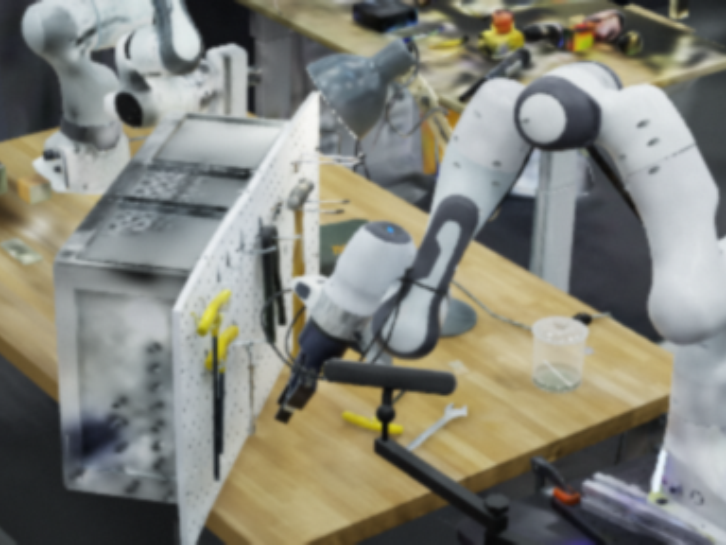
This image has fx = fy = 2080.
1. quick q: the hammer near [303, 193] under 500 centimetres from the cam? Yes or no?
Yes
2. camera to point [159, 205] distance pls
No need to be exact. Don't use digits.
Three hundred seventeen centimetres
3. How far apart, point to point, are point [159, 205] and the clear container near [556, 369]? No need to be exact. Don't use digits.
Seventy-three centimetres
